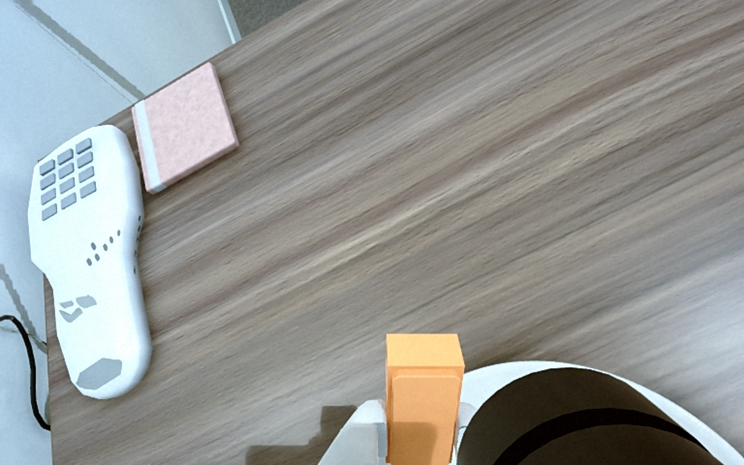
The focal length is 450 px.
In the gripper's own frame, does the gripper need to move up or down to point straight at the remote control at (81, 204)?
down
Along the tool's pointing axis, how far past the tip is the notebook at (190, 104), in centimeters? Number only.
26.6
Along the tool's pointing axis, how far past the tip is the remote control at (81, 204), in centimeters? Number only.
20.7
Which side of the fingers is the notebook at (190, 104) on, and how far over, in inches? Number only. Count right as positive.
-5.5
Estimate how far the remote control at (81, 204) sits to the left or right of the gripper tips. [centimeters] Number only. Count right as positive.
-20.5
